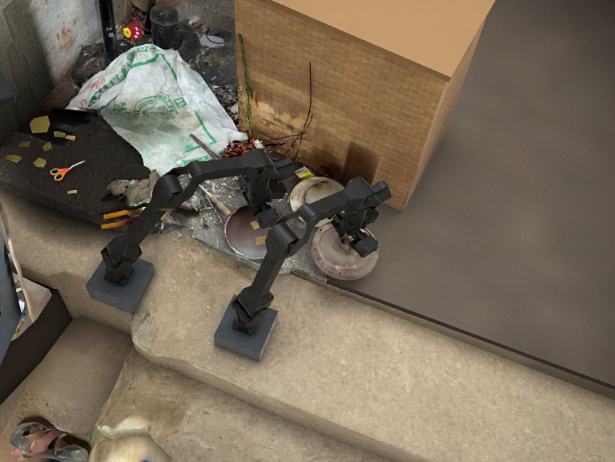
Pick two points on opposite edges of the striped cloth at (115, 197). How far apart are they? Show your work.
Physical size: about 23.2 cm
Edge pixels: (92, 211), (158, 173)
Size in pixels = sqrt((158 - 92)^2 + (211 - 173)^2) = 76 px
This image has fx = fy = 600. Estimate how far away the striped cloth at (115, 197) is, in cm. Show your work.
Depth = focal length * physical size / size in pixels = 600 * 23.2 / 76 = 183.2 cm
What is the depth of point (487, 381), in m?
1.765
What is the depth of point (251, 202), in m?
1.753
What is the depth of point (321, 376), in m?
1.721
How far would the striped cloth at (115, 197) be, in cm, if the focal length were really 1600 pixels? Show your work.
Depth = focal length * physical size / size in pixels = 1600 * 23.2 / 76 = 488.4 cm
